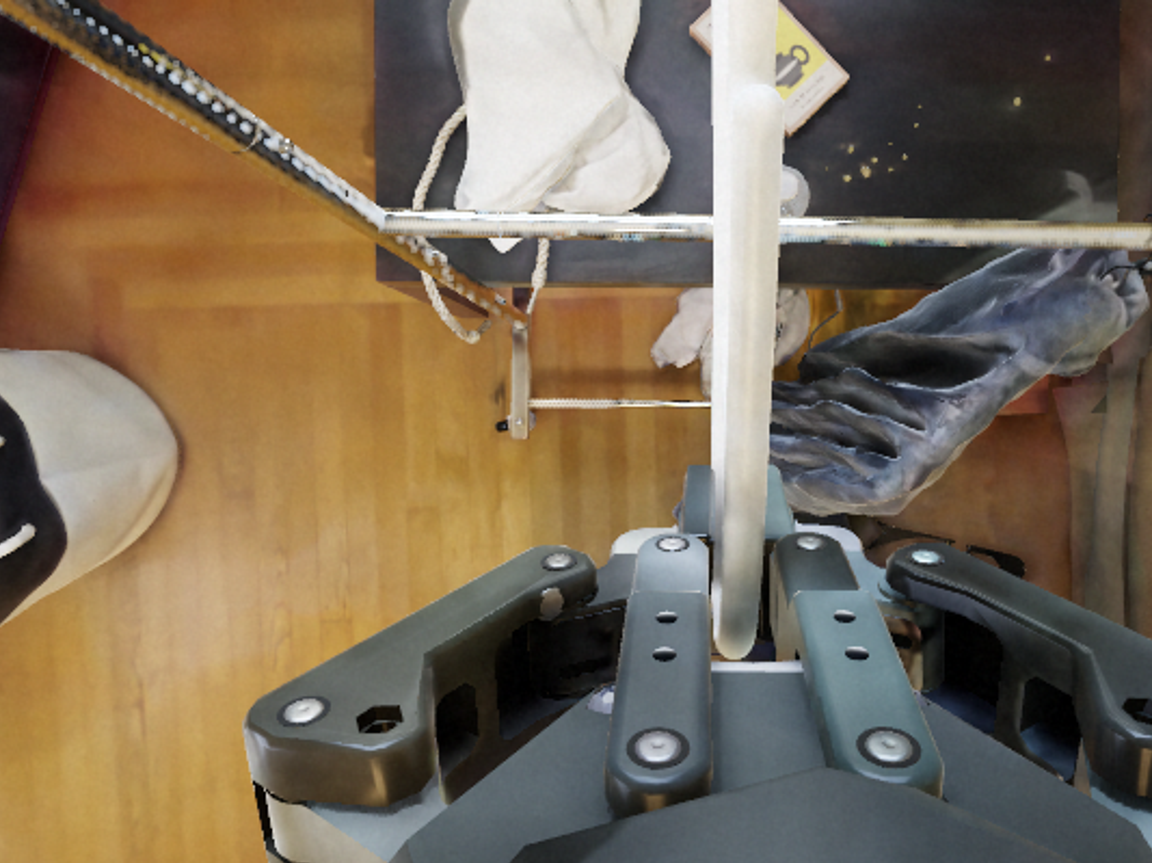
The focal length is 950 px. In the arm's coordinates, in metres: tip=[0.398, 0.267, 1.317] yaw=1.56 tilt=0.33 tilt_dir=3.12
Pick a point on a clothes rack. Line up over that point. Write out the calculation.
Clothes rack: at (113, 59)
Where the gripper would land: (679, 422)
Offset right in the picture: about -0.241 m
Offset up in the picture: about 0.163 m
Picture right, in the arm's axes = (cos(yaw), sin(yaw)) = (cos(1.56), sin(1.56)) = (0.011, 1.000)
Picture up, in the arm's axes = (-sin(yaw), cos(yaw)) = (-1.000, 0.011)
Move = offset right * picture right + offset up * picture up = -0.241 * (0.011, 1.000) + 0.163 * (-1.000, 0.011) = (-0.166, -0.239) m
Target = tip + move = (0.398, 0.267) + (-0.166, -0.239) = (0.232, 0.028) m
Distance to move = sqrt((-0.166)^2 + (-0.239)^2) = 0.291 m
Lined up already (within 0.02 m)? 0.291 >= 0.02, so no
